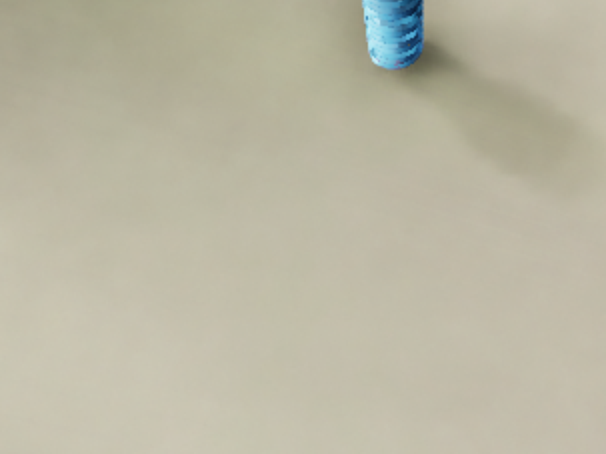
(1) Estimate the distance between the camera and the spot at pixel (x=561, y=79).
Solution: 0.094 m.
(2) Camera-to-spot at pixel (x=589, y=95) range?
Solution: 0.092 m.
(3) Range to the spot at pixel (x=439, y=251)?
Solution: 0.088 m.
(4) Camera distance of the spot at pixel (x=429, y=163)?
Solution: 0.093 m.
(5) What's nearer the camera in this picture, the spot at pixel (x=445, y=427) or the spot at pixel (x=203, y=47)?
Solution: The spot at pixel (x=445, y=427).
